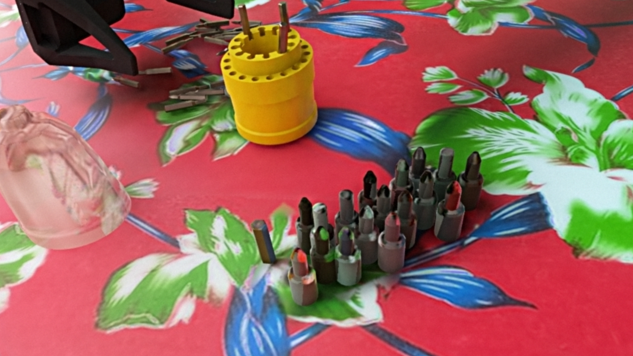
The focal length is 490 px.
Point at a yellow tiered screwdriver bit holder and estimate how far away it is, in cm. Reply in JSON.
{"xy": [265, 98], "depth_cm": 25.5}
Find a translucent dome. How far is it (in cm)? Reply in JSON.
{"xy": [44, 195], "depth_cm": 22.5}
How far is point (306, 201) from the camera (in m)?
0.205
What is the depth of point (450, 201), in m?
0.205
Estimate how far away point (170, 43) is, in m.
0.378
